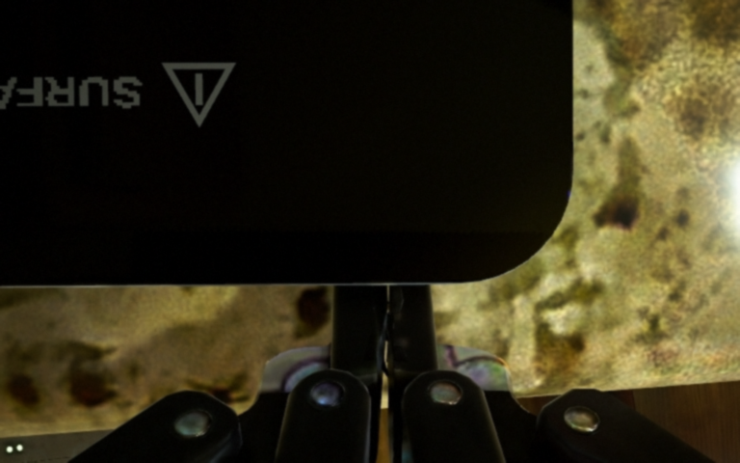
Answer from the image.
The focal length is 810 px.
Depth-wise, along the approach, point [532, 285] lies in front of the fingers by 1.6 centimetres.
Depth-wise, along the approach, point [732, 292] lies in front of the fingers by 1.5 centimetres.
Depth-wise, along the approach, point [578, 104] lies in front of the fingers by 3.4 centimetres.
